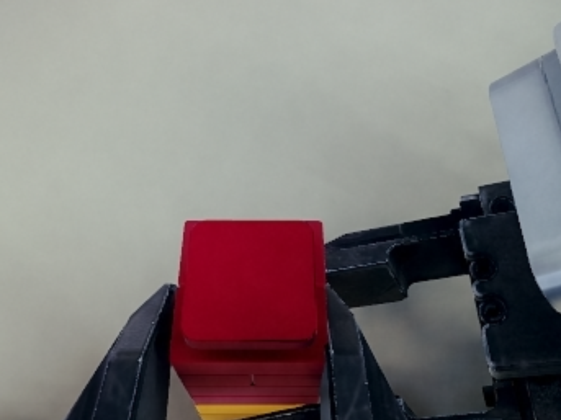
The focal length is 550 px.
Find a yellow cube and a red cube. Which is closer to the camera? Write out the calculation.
Yellow cube: pixel (215, 412), depth ~ 14.6 cm
Red cube: pixel (272, 298), depth ~ 11.0 cm
Compare the depths: 11.0 < 14.6
Answer: red cube
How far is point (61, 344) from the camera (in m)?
0.19
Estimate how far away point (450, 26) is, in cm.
28.0
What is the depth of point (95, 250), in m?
0.21
